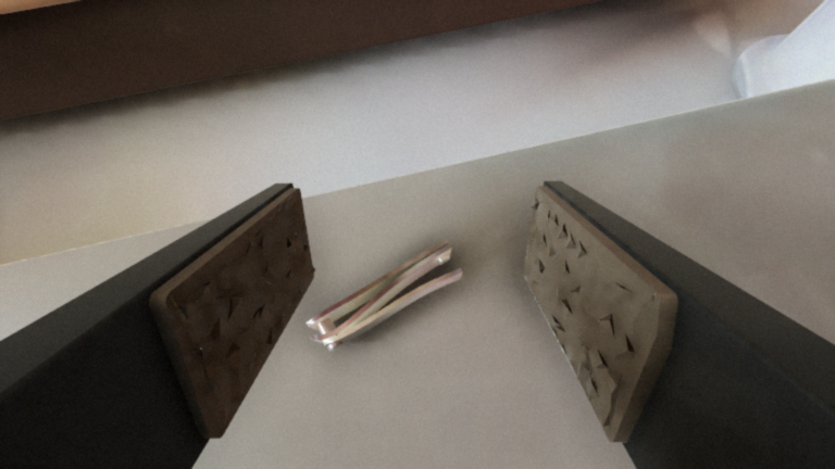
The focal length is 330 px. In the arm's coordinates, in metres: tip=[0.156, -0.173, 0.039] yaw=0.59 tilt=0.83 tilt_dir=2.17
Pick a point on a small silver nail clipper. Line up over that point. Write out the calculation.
Small silver nail clipper: pixel (418, 269)
Spot straight below the gripper: (419, 263)
Offset right in the picture ≈ -0.001 m
Offset up in the picture ≈ -0.005 m
Picture right, in the arm's axes = (cos(yaw), sin(yaw)) = (cos(0.59), sin(0.59)) = (0.831, 0.556)
Picture up, in the arm's axes = (-sin(yaw), cos(yaw)) = (-0.556, 0.831)
Move = offset right · picture right + offset up · picture up = -0.001 · (0.831, 0.556) + (-0.005) · (-0.556, 0.831) = (0.002, -0.005) m
Target = tip + move = (0.156, -0.173) + (0.002, -0.005) = (0.158, -0.178) m
Length of the move = √(0.002² + (-0.005)²) = 0.005 m
Lined up before moving (within 0.02 m)? 0.005 < 0.02, so yes
